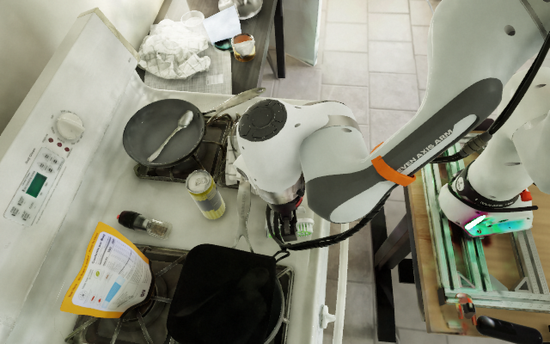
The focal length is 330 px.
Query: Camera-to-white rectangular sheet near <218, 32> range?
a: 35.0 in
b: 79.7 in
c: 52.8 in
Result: c
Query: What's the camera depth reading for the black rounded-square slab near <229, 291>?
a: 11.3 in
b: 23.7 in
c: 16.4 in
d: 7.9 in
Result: b
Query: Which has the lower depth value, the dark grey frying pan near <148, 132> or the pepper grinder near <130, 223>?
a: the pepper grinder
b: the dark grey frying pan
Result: a
